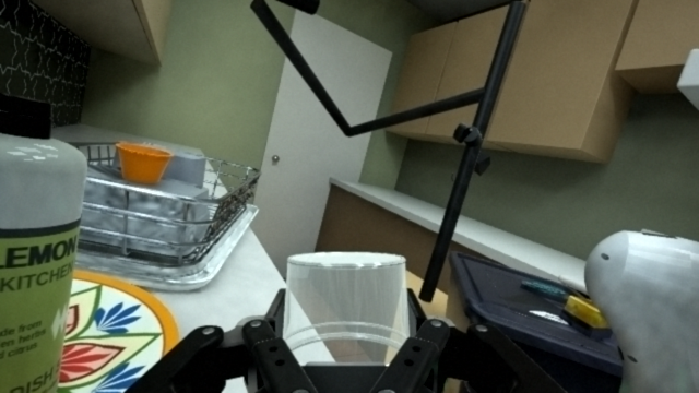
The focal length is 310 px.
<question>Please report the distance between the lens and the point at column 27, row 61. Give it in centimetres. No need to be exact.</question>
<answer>106 centimetres</answer>
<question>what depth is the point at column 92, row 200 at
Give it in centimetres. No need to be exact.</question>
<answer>42 centimetres</answer>
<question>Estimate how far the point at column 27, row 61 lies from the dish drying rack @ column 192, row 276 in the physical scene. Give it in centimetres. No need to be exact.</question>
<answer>122 centimetres</answer>
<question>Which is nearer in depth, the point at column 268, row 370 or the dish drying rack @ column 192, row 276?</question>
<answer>the point at column 268, row 370</answer>
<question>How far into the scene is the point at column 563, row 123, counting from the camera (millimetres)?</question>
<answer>1487 millimetres</answer>
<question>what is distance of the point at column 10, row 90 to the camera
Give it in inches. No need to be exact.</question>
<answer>39 inches</answer>
